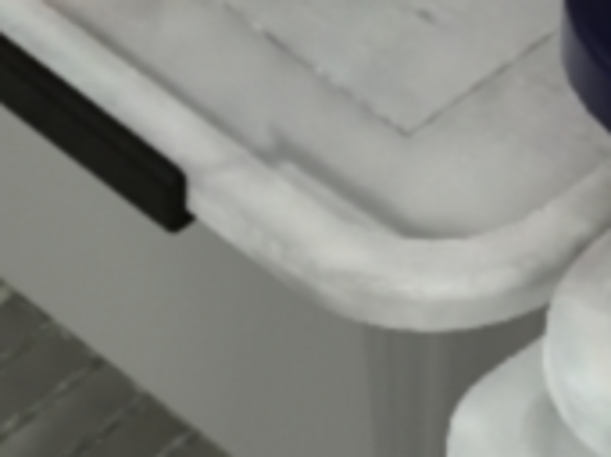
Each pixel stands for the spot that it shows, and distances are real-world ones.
Going straight from the point at (105, 87) to the point at (466, 426) covers 0.15 m.
Measured from the camera, the point at (94, 144) is 1.61 m away.
The depth at the point at (466, 426) is 1.54 m.
Measured point to point, the point at (566, 116) and the point at (166, 83) are 0.11 m apart.
The range from the camera to the point at (269, 30) is 1.63 m.
From the look of it, the point at (237, 123) is 1.61 m from the camera.
The straight-line distance between the point at (94, 144) and the point at (269, 30) is 0.06 m.
From the lens, the point at (105, 87) is about 1.61 m away.
